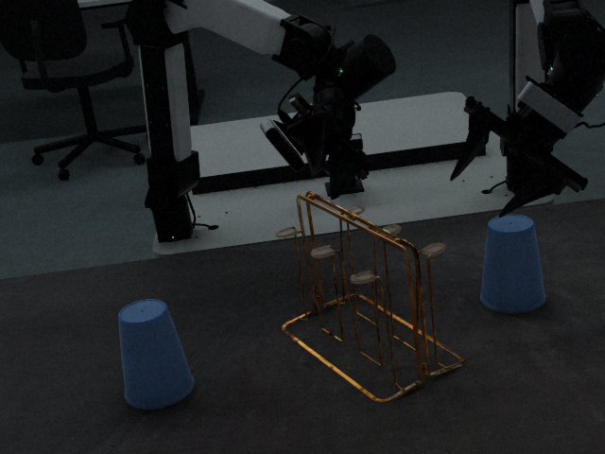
**Tell me the distance from the camera to the blue cup seen at x=146, y=339. Use a full sentence.**
By my estimate, the blue cup seen at x=146, y=339 is 3.2 ft from the camera.

**Less than 7.1 ft between the lens and the spot at x=300, y=187? Reply YES or NO.**
YES

**Please determine whether the spot at x=508, y=182 is closer to the camera than the gold wire cup rack seen at x=366, y=277. Reply YES or NO.**
NO

**Tell me the distance from the viewpoint to the spot at x=50, y=302. Use a full sentence.**
Relative to the camera, the spot at x=50, y=302 sits at a depth of 4.3 ft.

